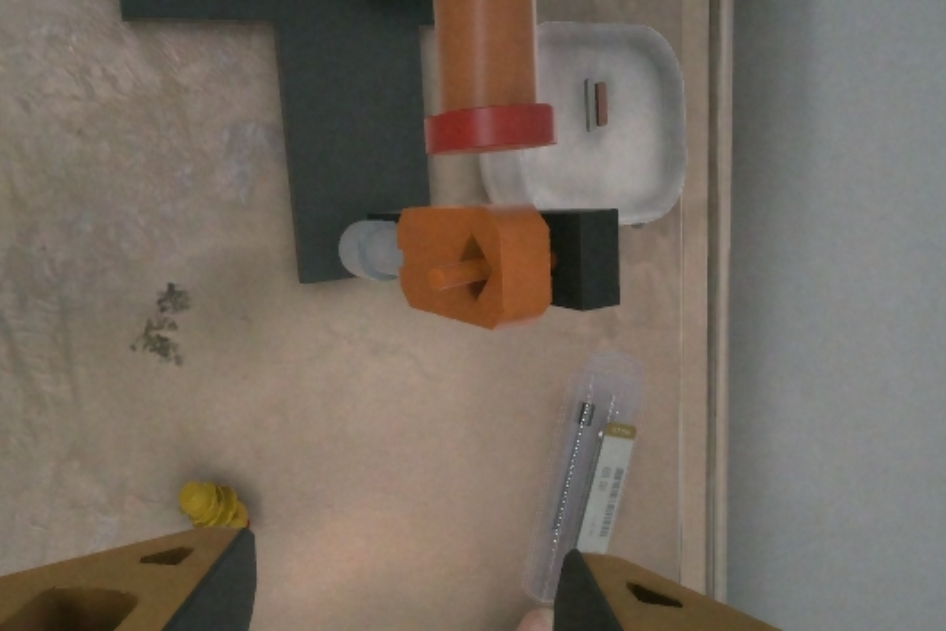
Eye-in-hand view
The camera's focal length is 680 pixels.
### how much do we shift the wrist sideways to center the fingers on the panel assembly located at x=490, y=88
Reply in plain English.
Maybe 11 millimetres to the right.

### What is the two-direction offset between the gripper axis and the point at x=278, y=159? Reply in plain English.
Move the gripper 65 millimetres to the left and 10 millimetres up.

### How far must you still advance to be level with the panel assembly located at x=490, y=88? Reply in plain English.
Looks like 59 millimetres.

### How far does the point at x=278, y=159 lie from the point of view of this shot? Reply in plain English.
I'd estimate 273 millimetres.

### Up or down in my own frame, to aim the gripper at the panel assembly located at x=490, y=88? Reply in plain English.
For pointing at the panel assembly located at x=490, y=88, the required vertical shift in gripper coordinates is up.

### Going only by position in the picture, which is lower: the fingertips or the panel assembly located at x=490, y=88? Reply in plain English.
The fingertips are lower in the picture.

